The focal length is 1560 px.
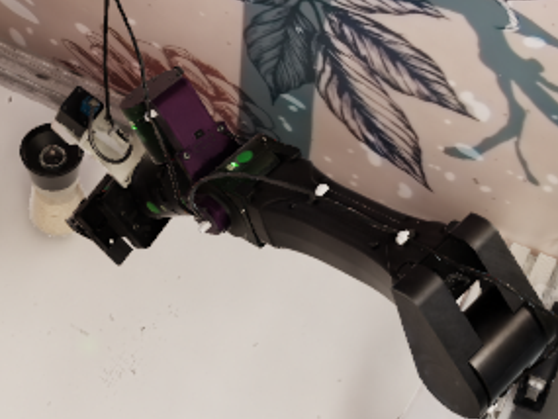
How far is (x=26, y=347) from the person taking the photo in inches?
61.59

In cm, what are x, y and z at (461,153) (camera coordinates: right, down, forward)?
(18.2, -5.6, 156.0)

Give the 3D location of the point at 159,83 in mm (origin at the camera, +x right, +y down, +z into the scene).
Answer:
(-101, -107, 1325)

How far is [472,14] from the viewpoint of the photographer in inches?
53.65

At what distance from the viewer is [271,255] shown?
1633mm

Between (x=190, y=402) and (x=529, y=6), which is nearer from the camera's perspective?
(x=529, y=6)

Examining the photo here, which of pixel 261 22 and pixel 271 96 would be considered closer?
pixel 261 22

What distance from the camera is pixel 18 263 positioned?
1.610m

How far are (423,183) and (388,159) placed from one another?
0.149ft

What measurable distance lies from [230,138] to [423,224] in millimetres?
228

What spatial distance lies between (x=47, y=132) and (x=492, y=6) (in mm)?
472

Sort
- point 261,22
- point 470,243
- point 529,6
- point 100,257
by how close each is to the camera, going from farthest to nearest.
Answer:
point 100,257 → point 261,22 → point 529,6 → point 470,243

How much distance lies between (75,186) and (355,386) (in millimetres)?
345

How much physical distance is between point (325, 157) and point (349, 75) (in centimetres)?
17.3

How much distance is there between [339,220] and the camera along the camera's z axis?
119.7 centimetres

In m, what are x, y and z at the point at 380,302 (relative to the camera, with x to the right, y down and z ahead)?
(0.105, 0.096, 1.615)

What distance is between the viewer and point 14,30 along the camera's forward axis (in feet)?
5.803

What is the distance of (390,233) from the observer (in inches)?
45.97

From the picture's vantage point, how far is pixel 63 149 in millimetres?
1551

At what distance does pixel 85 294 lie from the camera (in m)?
1.597

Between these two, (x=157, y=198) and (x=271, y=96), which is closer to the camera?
(x=157, y=198)

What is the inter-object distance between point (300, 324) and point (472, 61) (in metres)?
0.344

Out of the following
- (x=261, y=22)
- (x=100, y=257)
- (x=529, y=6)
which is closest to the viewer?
(x=529, y=6)
